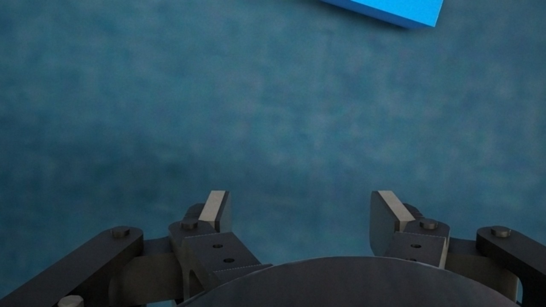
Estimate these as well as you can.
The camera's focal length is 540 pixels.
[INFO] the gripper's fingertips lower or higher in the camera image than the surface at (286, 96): lower
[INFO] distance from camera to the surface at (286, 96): 0.297m
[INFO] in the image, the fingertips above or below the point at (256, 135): below
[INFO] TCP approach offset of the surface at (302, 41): 0.110m
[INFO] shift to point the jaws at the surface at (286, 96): 0.003m left, 0.034m up
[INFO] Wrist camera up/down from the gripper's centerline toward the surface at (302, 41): up
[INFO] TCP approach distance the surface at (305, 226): 0.109m
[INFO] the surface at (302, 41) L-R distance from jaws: 0.005m right
